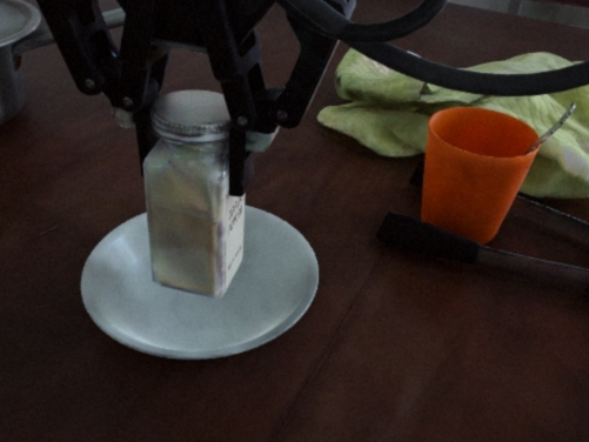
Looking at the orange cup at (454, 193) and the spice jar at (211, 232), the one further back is the orange cup.
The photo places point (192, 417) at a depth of 29.7 cm.
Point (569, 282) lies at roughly 38.8 cm from the camera.
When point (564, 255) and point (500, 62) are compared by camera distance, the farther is point (500, 62).
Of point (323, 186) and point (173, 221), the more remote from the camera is point (323, 186).
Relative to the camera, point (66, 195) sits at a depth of 45.0 cm.
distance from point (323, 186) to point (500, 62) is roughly 26.2 cm
